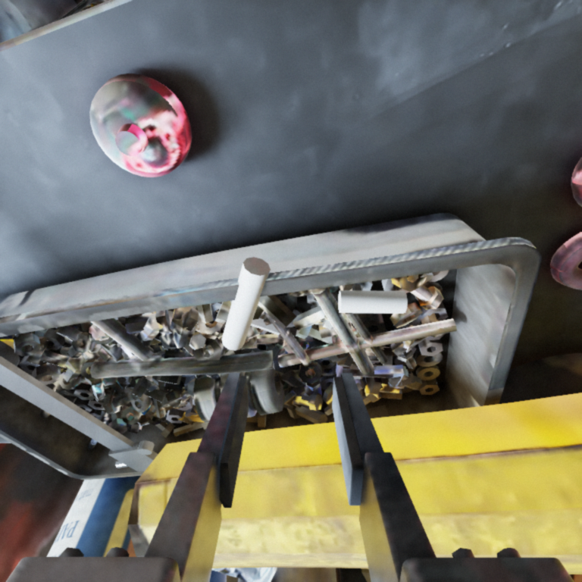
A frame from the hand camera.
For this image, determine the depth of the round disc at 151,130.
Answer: 14.3 cm
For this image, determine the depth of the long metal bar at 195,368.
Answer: 23.3 cm
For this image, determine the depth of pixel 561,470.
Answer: 16.1 cm
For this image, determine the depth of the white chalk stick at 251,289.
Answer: 15.2 cm
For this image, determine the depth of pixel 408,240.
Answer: 17.1 cm
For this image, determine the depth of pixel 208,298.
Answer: 16.1 cm
